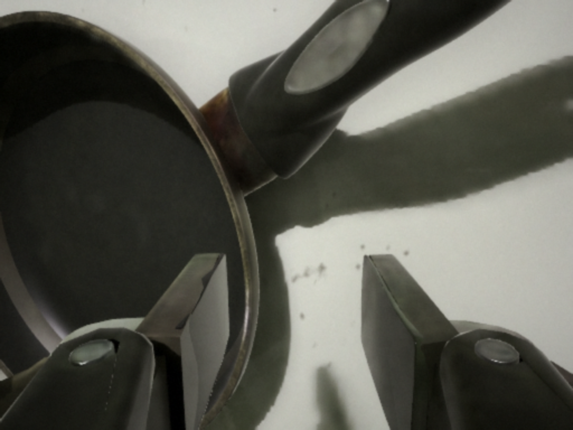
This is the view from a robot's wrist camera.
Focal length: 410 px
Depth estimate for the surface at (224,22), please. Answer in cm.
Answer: Roughly 17 cm
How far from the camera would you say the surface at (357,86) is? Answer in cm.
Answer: Roughly 11 cm
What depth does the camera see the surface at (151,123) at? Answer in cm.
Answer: Roughly 19 cm
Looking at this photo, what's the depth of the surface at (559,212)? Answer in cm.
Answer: Roughly 14 cm
